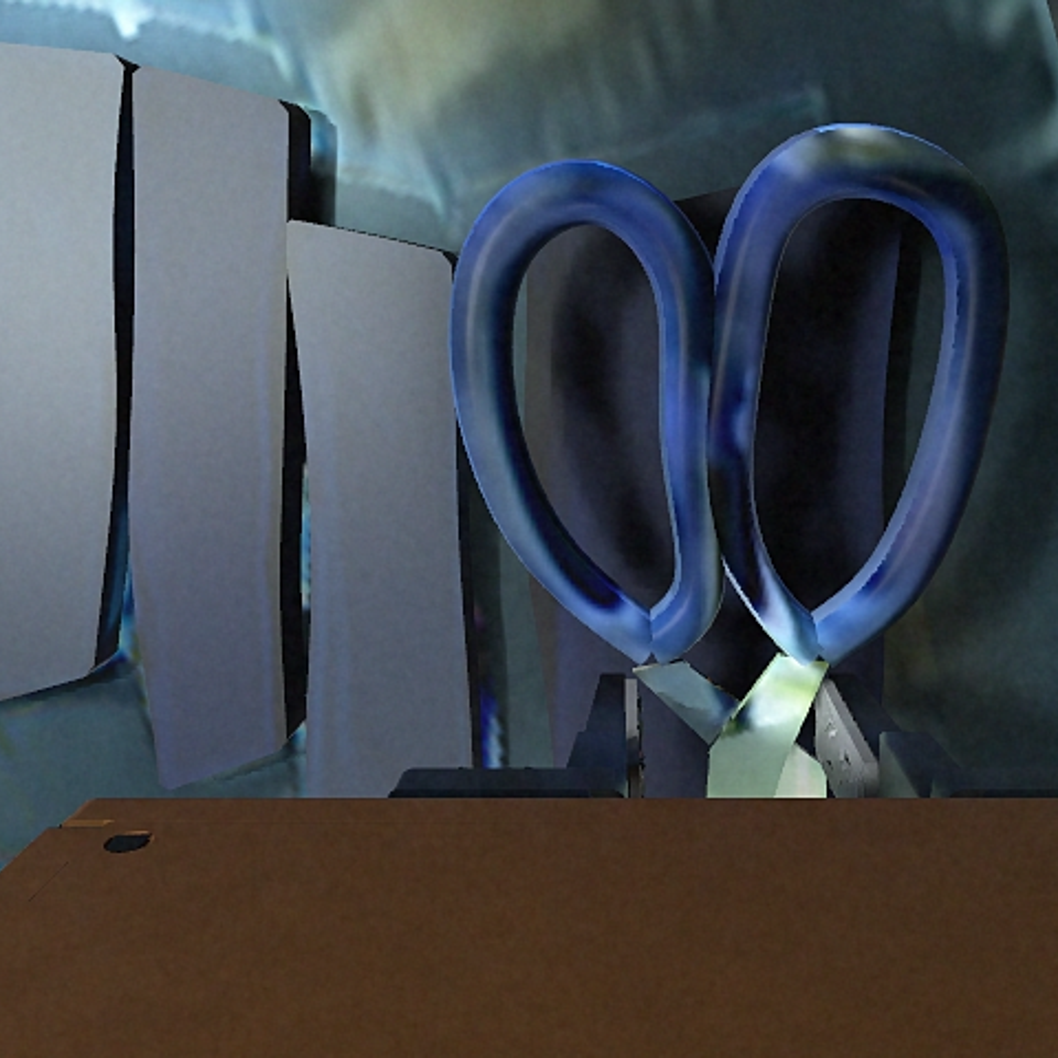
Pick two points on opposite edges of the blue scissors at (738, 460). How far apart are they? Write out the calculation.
Real size ≈ 8.4 cm
Endpoints: (470, 460), (980, 460)
Size in the image = 980 − 470 = 510 px
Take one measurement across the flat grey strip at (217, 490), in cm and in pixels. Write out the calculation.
Real size ≈ 13.3 cm
Endpoints: (215, 773), (221, 84)
Size in the image = √((221 − 215)² + (773 − 84)²) = 689 px
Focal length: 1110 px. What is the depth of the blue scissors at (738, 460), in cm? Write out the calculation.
Distance = focal length × real size / size in the image = 1110 × 8.4 / 510 = 18.3 cm
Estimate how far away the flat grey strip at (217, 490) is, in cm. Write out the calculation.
Distance = focal length × real size / size in the image = 1110 × 13.3 / 689 = 21.4 cm
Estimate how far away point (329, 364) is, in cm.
21.0
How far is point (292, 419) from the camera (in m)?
0.217
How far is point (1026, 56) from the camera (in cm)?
21.0
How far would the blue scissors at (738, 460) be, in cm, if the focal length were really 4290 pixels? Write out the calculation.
Distance = focal length × real size / size in the image = 4290 × 8.4 / 510 = 70.7 cm
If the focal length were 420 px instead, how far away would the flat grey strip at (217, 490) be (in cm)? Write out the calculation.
Distance = focal length × real size / size in the image = 420 × 13.3 / 689 = 8.1 cm
